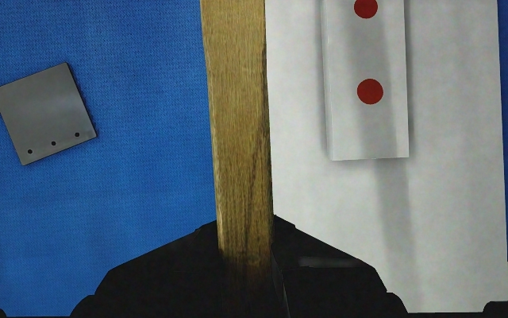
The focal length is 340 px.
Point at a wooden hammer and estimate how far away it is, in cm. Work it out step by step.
Position in the image: (236, 65)
Edge pixels: (212, 158), (270, 155)
Span in pixels = √((270 − 212)² + (158 − 155)²) = 58 px
Physical span ≈ 1.9 cm
Distance = focal length × physical span / span in pixels = 340 × 1.9 / 58 = 11.1 cm
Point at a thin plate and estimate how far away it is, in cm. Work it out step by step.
Position in the image: (52, 114)
Edge pixels: (29, 75), (60, 151)
Span in pixels = √((60 − 29)² + (151 − 75)²) = 82 px
Physical span ≈ 6.3 cm
Distance = focal length × physical span / span in pixels = 340 × 6.3 / 82 = 26.1 cm
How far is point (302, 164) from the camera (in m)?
0.260
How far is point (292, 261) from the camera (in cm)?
9.3
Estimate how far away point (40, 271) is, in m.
0.269
